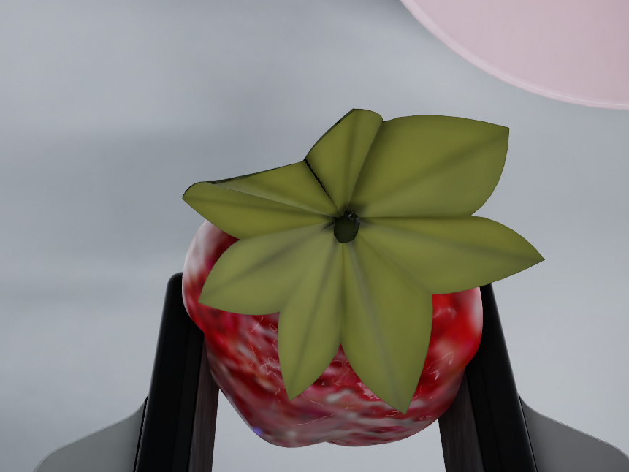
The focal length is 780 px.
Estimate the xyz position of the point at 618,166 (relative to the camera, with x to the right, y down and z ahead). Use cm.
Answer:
(8.3, -1.9, 21.4)

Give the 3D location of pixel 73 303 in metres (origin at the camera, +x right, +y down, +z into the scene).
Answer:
(-0.078, 0.022, 0.253)

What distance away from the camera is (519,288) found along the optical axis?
0.810 ft

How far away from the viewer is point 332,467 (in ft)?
1.04

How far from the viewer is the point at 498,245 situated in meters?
0.09

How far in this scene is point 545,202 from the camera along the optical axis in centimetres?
22.3

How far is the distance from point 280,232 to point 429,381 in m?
0.03

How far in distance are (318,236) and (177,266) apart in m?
0.16

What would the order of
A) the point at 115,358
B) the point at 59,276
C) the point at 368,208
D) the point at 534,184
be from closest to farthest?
1. the point at 368,208
2. the point at 534,184
3. the point at 59,276
4. the point at 115,358

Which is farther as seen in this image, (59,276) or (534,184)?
(59,276)

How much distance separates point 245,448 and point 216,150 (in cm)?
14.6

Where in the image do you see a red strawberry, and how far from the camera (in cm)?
[325,286], 8.7 cm

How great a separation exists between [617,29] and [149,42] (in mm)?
105

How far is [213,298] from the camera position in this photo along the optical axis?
3.41 inches

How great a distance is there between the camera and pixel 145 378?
27.9 centimetres

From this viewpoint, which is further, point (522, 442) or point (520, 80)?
point (520, 80)

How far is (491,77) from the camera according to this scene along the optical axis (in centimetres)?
19.5

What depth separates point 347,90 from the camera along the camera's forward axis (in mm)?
198
